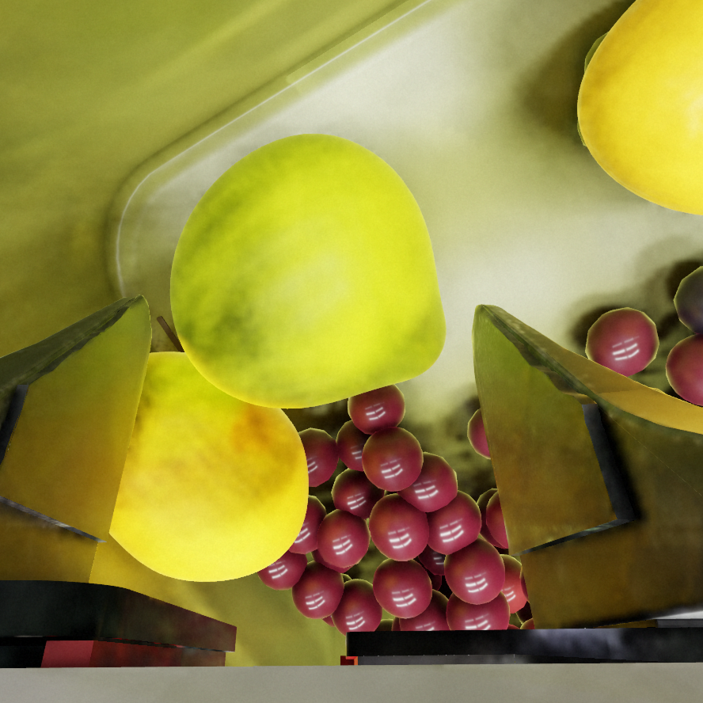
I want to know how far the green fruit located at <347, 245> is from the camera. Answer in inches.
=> Roughly 4.5 in.
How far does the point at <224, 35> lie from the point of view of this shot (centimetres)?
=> 11.9 cm, roughly.
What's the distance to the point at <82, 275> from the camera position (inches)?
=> It's 7.9 in away.
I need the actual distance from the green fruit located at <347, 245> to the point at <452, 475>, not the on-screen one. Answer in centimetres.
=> Looks like 11.7 cm.
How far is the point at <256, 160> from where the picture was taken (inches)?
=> It's 4.9 in away.
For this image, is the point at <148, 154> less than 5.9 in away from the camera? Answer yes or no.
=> no
